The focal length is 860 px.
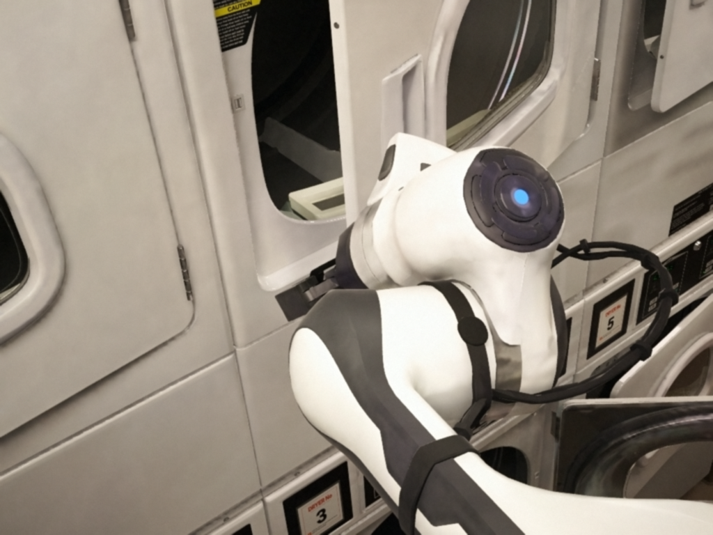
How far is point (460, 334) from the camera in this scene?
52.5cm

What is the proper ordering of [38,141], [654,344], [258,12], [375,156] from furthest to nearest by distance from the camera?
[654,344] > [258,12] > [375,156] > [38,141]

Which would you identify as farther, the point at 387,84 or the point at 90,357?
the point at 90,357

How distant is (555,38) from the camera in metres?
1.091

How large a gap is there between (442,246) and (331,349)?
0.322ft

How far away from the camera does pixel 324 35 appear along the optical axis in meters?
1.675

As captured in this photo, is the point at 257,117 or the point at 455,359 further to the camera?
the point at 257,117

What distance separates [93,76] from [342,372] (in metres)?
0.428

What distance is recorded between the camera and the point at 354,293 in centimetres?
53.3

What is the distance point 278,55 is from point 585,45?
26.63 inches

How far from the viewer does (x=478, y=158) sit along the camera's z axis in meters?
0.526

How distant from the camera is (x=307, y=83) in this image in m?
1.673

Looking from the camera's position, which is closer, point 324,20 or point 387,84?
point 387,84

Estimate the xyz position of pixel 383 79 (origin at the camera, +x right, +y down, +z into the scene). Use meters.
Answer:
(0.025, -0.172, 0.788)

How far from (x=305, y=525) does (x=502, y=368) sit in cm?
86.7

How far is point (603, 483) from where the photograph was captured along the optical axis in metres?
1.776

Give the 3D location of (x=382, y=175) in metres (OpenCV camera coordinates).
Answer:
(0.020, -0.072, 0.669)

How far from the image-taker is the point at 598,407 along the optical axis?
1.639 meters

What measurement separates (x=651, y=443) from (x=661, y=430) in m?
0.047

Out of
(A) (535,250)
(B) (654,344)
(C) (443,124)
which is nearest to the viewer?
(A) (535,250)

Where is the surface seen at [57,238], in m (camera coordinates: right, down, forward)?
(-0.281, -0.027, 0.807)

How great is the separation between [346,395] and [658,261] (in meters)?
0.312

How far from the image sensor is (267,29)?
1.629m
